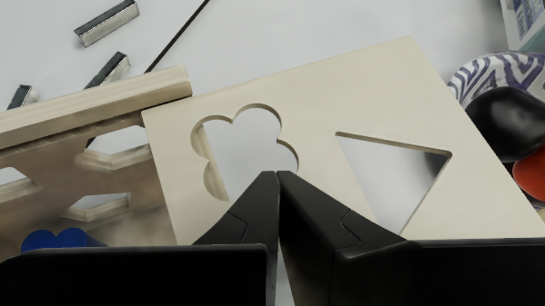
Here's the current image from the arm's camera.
Tell me whether the metal bar near (102, 21) sits left of the fingers. Return a boolean. Answer: True
Distance from the end of the fingers to the surface at (361, 55), please. (Unit: m) Roughly is fine. Tell me briefly. Answer: Around 0.09 meters to the surface at (361, 55).
If the gripper were to line up with the surface at (539, 72), would it shift left or right? Answer in a sentence. Answer: It's right for the surface at (539, 72).
Is the surface at (487, 220) positioned to the left or right of the gripper in this frame? Tell me briefly. Answer: Right, I think.
How far must I push the gripper forward so the fingertips line up with the metal bar near (102, 21), in m? Roughly is fine. Tell me briefly. Answer: About 0.24 meters along the axis.
